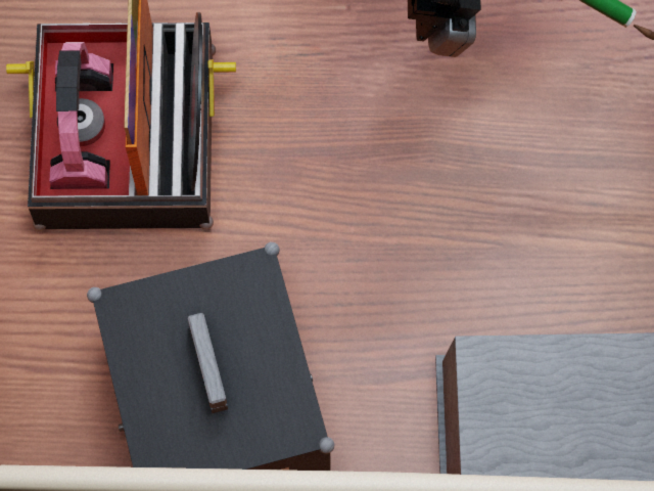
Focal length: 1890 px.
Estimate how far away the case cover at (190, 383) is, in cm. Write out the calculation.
True size ≈ 14.0 cm
Endpoints: (117, 402), (305, 354)
Size in pixels = √((305 - 117)² + (402 - 354)²) = 194 px
Depth = focal length · true size / size in pixels = 1890 · 14.0 / 194 = 136.4 cm
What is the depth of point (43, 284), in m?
1.51
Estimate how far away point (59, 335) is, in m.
1.49
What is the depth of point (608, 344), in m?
1.40
